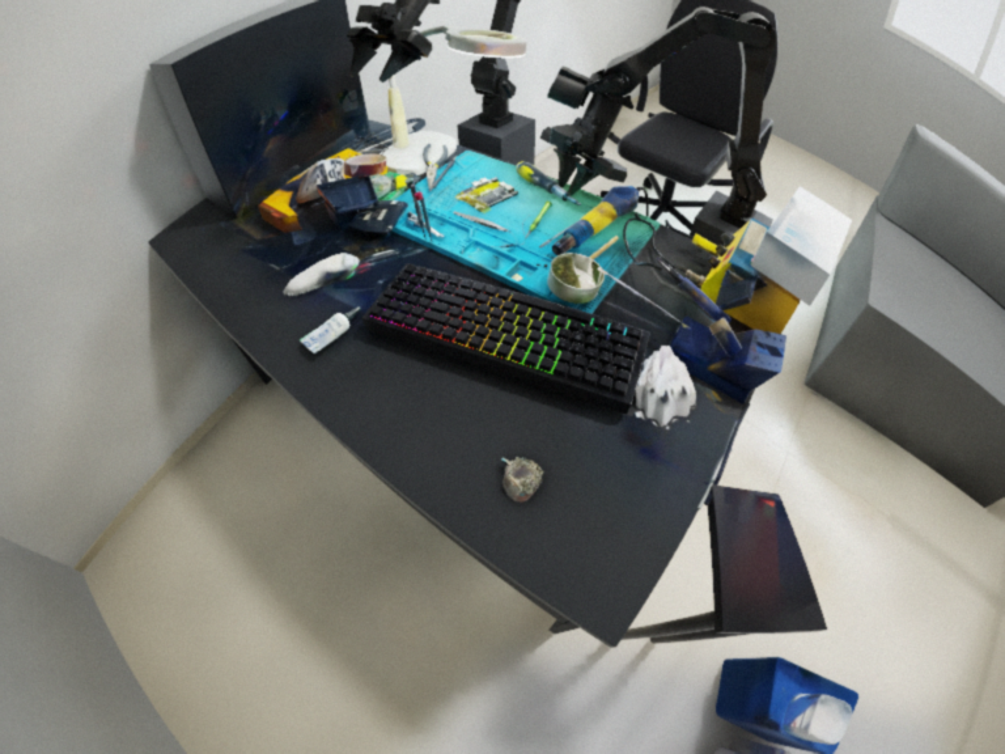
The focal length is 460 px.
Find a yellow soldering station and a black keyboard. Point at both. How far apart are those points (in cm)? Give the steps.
Yellow soldering station: pixel (734, 295), depth ~ 56.0 cm
Black keyboard: pixel (487, 321), depth ~ 60.9 cm
Difference in the image plane ~ 33.6 cm
Depth difference = 60.9 - 56.0 = 4.9 cm
Total distance = sqrt(difference in the image plane**2 + depth difference**2) = sqrt(33.6**2 + 4.9**2) = 34.0 cm
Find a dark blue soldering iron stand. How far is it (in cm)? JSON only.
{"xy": [715, 367], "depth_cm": 57.3}
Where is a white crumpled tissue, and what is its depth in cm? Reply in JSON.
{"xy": [657, 397], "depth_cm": 55.6}
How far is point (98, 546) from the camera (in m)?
1.026
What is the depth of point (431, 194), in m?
0.836
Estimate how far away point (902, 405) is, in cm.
109.2
